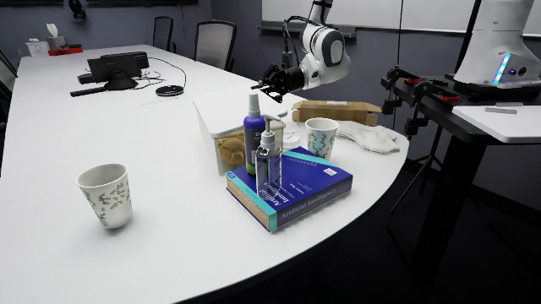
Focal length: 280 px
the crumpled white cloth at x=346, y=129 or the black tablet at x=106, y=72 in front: the crumpled white cloth
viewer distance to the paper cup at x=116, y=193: 1.7 feet
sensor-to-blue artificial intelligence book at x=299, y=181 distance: 2.0 feet
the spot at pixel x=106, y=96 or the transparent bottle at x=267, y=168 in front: the transparent bottle at x=267, y=168
